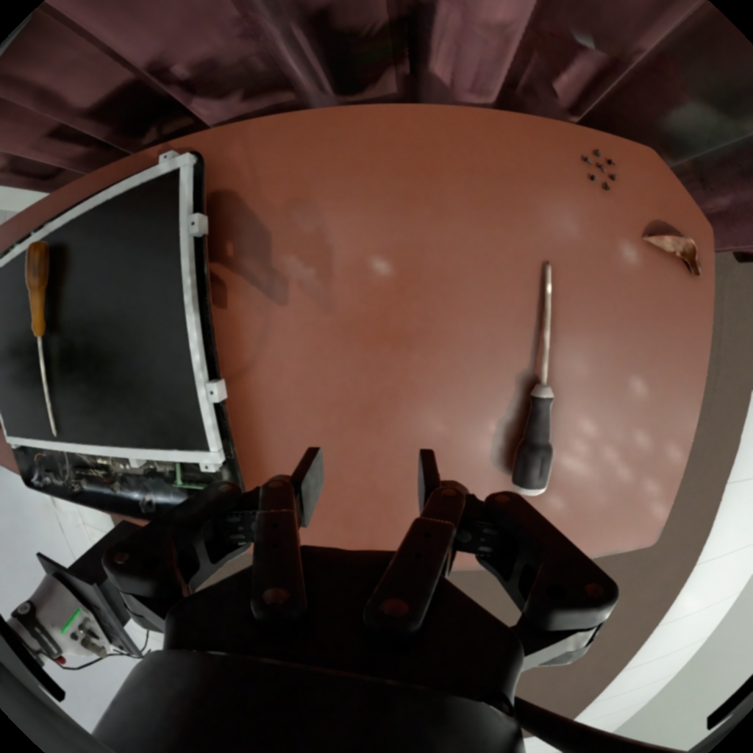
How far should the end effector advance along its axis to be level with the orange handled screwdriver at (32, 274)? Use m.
0.059

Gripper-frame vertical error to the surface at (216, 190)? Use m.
up by 0.183

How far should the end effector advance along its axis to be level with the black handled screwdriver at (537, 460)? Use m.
0.083

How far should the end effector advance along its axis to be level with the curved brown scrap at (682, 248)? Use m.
0.095

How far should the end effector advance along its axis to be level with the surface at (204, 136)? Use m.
0.122

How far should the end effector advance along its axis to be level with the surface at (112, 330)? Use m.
0.082

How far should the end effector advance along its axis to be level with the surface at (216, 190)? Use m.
0.121

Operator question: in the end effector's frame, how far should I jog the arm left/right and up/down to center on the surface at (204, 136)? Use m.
left by 0.165, up by 0.244

